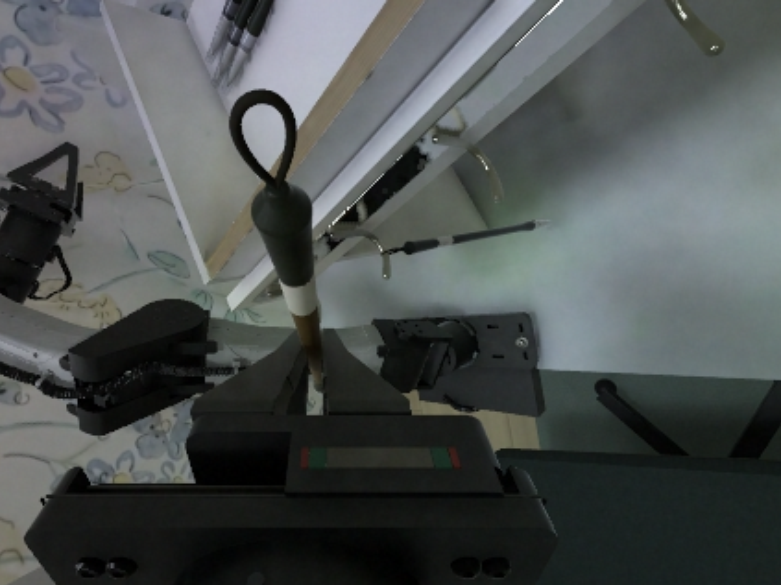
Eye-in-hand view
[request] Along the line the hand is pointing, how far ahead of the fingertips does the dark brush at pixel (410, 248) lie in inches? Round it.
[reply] approx. 4 in
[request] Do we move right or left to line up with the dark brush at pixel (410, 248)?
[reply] right
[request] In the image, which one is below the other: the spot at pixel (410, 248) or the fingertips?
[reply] the fingertips
